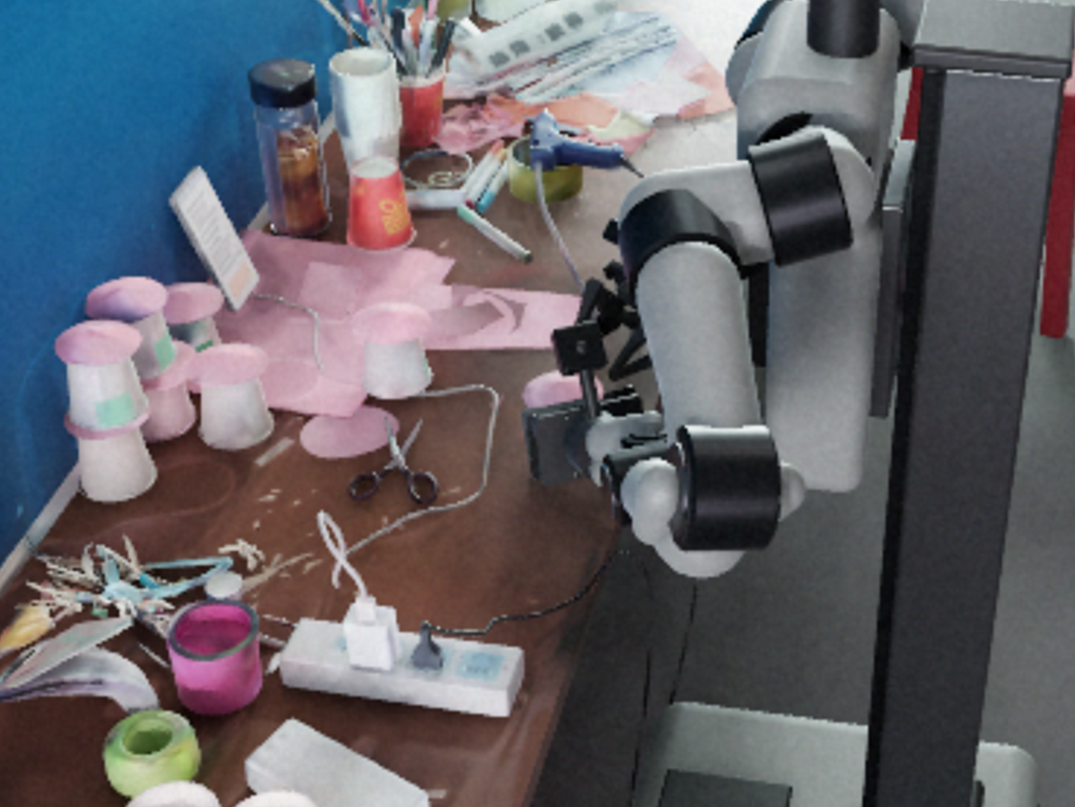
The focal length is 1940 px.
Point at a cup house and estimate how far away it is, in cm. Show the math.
Pixel: (158, 348)
Endpoints: (110, 283), (171, 358)
Apparent size = √((171 - 110)² + (358 - 283)²) = 97 px
Actual size ≈ 8.9 cm
Depth = focal length × actual size / apparent size = 1940 × 8.9 / 97 = 178.0 cm
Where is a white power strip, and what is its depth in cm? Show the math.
Pixel: (324, 642)
Endpoints: (283, 650), (521, 684)
Apparent size = √((521 - 283)² + (684 - 650)²) = 240 px
Actual size ≈ 19.9 cm
Depth = focal length × actual size / apparent size = 1940 × 19.9 / 240 = 160.9 cm
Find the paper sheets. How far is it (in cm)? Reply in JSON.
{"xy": [656, 88], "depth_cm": 246.2}
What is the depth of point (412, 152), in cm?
234.3
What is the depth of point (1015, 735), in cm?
261.4
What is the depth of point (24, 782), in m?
1.523
